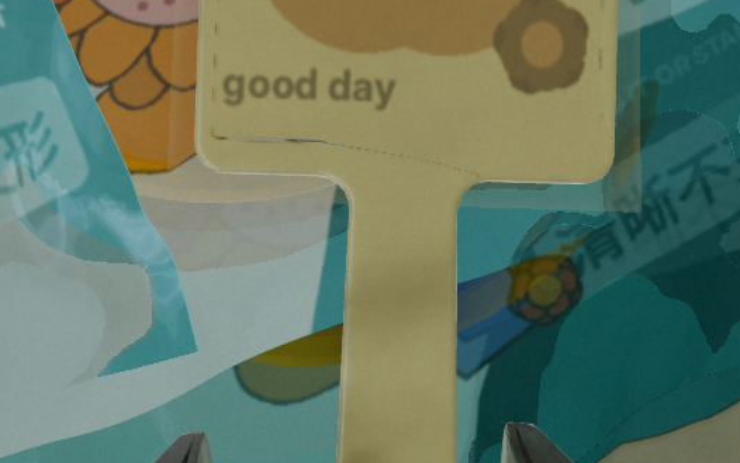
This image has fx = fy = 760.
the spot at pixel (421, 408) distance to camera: 13 cm
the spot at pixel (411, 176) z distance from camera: 13 cm
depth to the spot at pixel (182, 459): 9 cm
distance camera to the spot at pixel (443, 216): 13 cm
